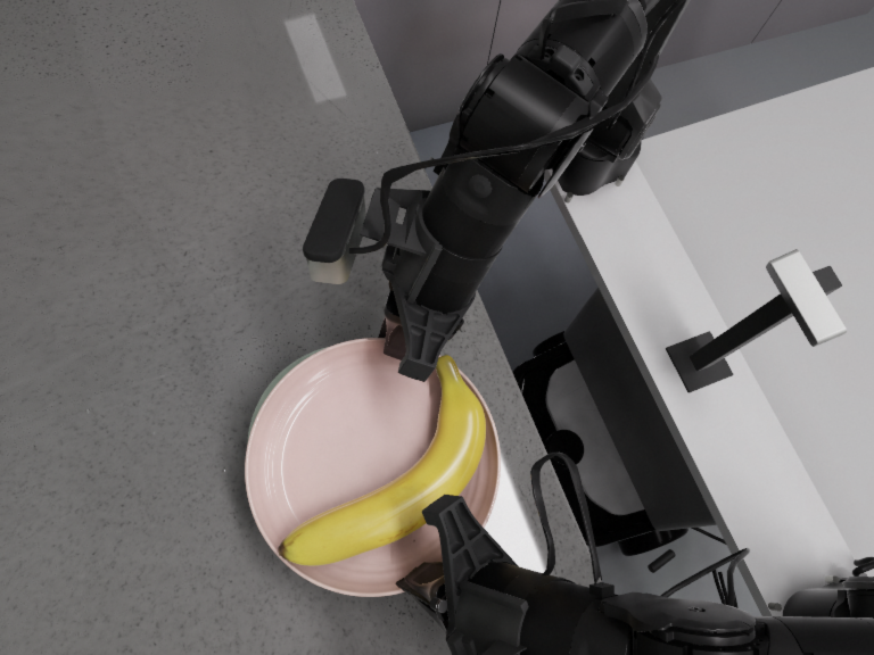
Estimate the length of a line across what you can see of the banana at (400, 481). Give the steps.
Physical size ≈ 15.5 cm
Opposite edges: (332, 562), (474, 395)
Size in the image = √((474 − 332)² + (562 − 395)²) = 219 px
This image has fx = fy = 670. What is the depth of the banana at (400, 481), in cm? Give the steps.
Distance = focal length × physical size / size in the image = 670 × 15.5 / 219 = 47.4 cm
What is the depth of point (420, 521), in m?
0.47
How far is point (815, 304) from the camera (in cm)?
53.9
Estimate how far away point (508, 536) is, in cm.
60.5
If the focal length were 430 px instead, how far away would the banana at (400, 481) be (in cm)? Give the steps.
Distance = focal length × physical size / size in the image = 430 × 15.5 / 219 = 30.4 cm
